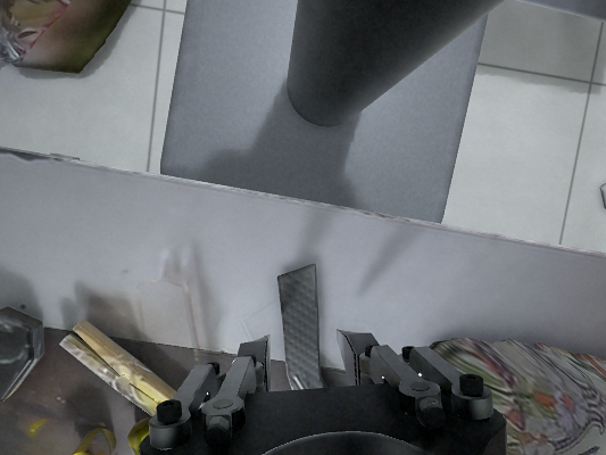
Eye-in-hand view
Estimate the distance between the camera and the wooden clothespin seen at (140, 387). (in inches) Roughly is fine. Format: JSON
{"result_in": 9}
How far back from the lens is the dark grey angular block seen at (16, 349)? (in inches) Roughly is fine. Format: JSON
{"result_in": 9}
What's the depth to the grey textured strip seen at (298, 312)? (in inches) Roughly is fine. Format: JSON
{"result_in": 9}
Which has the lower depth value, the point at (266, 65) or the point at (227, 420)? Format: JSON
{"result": "point at (227, 420)"}
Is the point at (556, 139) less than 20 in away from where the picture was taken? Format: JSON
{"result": false}
